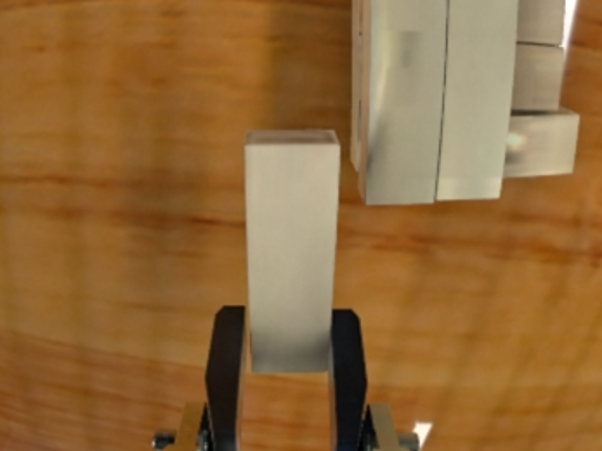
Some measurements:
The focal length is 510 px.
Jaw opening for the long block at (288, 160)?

0.9 in

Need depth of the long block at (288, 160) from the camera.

5.0 in

